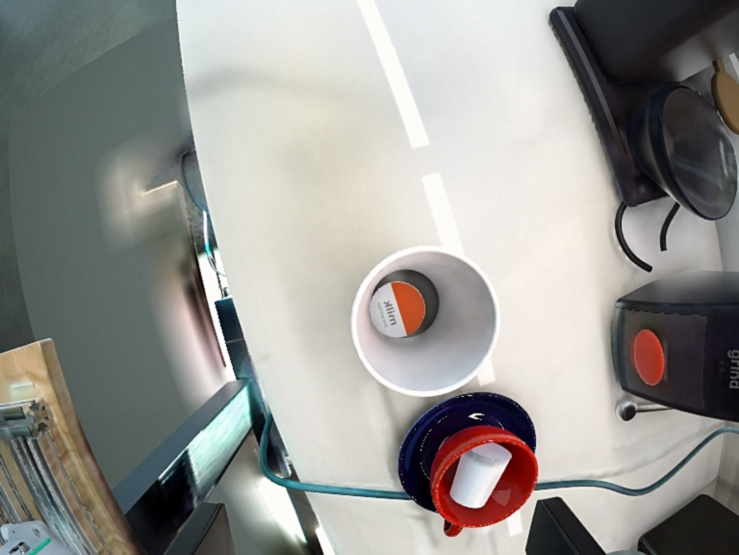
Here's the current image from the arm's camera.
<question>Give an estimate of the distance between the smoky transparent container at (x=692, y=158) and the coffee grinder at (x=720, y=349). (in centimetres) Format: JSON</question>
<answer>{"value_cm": 21.4}</answer>
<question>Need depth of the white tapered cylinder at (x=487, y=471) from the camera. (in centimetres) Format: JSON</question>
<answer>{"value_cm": 26.2}</answer>
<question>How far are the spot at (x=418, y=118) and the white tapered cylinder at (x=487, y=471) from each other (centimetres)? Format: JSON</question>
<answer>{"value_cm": 31.2}</answer>
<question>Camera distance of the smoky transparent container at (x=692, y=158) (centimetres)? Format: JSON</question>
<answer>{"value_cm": 27.7}</answer>
